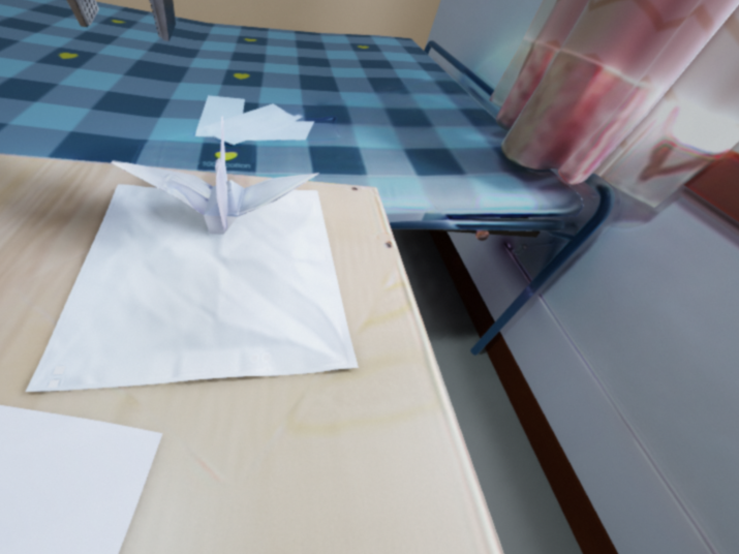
measured depth of the spot at <696, 125> (cm) = 62
depth to the paper offcut at <254, 128> (cm) = 69
shallower of the white paper square at <149, 302> and the origami crane at <238, 198> = white paper square
viewer distance to the spot at <381, 334> (cm) = 29
